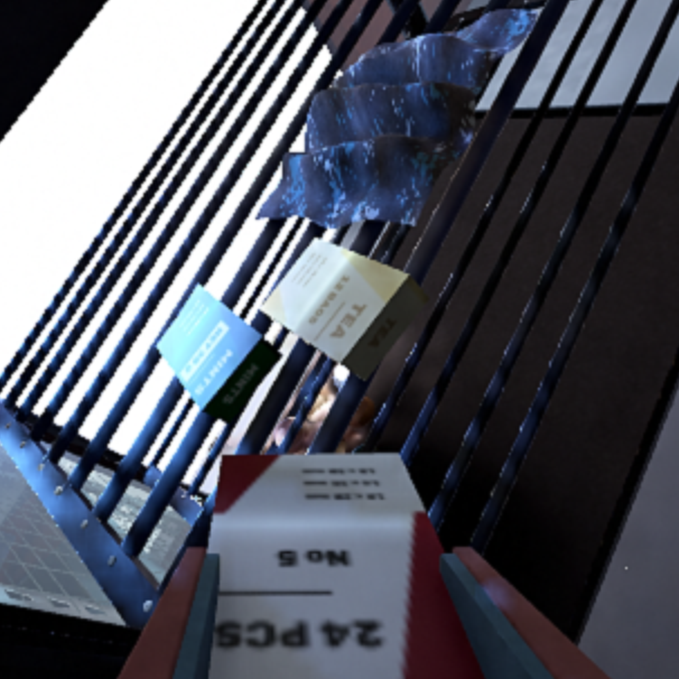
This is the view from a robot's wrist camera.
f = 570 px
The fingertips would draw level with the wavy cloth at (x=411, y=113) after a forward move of 22.9 cm.
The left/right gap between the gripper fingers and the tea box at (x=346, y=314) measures 2.7 cm right.
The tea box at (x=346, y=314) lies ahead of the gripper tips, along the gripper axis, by 17.1 cm.
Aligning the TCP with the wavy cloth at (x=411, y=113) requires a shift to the right.
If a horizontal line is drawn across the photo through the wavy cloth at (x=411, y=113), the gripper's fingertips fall below it.
